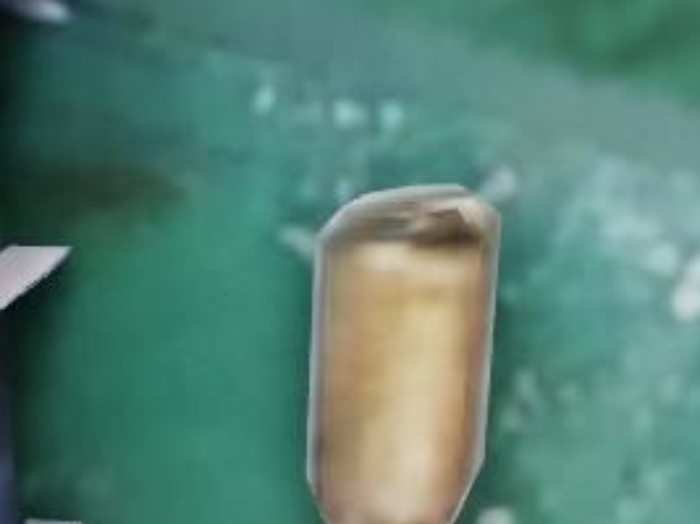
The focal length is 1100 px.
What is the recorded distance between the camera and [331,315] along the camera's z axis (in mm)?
165

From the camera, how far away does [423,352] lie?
0.164 meters

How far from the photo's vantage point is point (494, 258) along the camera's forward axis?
17.2 centimetres

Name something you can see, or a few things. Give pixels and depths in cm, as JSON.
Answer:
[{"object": "amber screwdriver", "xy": [391, 284], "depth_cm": 16.0}]

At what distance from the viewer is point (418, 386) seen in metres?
0.166

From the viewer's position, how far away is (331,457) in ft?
0.565

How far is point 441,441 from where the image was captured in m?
0.170

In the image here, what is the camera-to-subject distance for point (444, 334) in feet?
0.539

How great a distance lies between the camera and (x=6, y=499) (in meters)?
0.207
